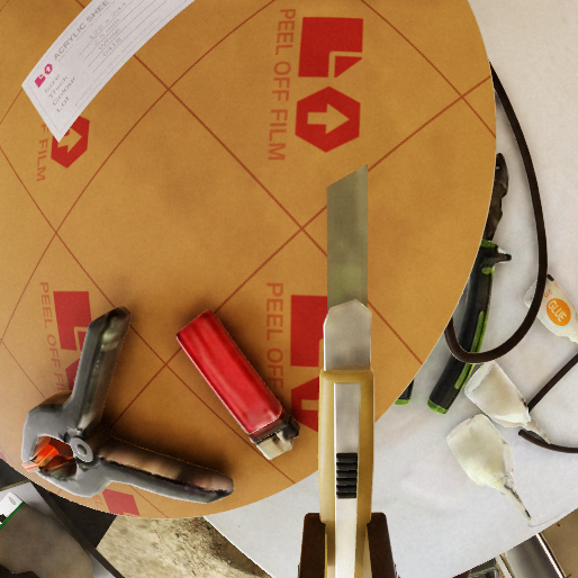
Prompt: Which way to the black power cord located at (536, 303) from the tool tip, left or right?
Response: Right

Prompt: Which way to the red lighter located at (263, 431) from the tool tip, left or right?
Response: Left

Prompt: Which way to the black spring clamp located at (89, 441) from the tool tip, left or right?
Response: Left

Prompt: How much further along its pointing direction must the tool tip go to reach the level of the black power cord located at (536, 303) in inches?
Response: 5 inches

Prompt: Please estimate how far the black spring clamp located at (89, 441) lies ahead of the gripper tips along its pointing axis. Use inches.
Response: 2 inches

Prompt: In the eye-in-hand camera, how far vertically is the black power cord located at (536, 303) from the gripper's approach line in inches?
Response: Up 2 inches

